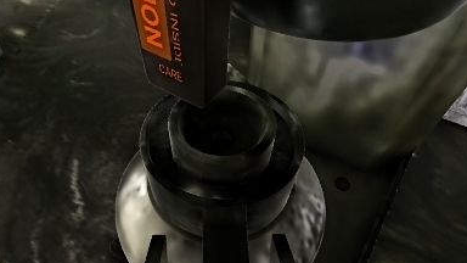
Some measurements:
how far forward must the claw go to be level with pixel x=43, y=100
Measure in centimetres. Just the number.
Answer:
32.2
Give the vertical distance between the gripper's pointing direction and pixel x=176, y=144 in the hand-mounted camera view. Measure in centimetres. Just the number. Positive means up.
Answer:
+5.3
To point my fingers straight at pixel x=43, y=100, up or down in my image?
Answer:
up
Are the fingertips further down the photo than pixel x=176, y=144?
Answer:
yes
